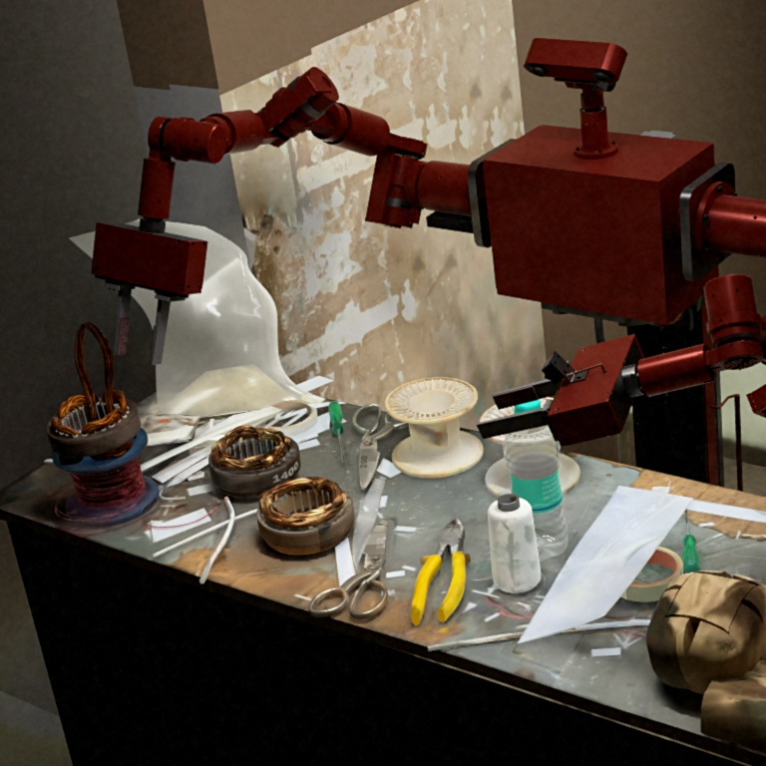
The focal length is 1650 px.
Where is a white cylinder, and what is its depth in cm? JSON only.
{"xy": [507, 540], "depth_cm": 207.7}
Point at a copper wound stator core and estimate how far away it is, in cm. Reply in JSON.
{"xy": [113, 418], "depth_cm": 235.2}
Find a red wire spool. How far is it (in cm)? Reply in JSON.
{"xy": [104, 484], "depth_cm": 239.8}
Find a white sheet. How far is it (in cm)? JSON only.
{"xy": [597, 578], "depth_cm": 207.3}
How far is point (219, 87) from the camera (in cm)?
256.0
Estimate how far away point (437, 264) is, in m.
3.089
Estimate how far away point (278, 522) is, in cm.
223.8
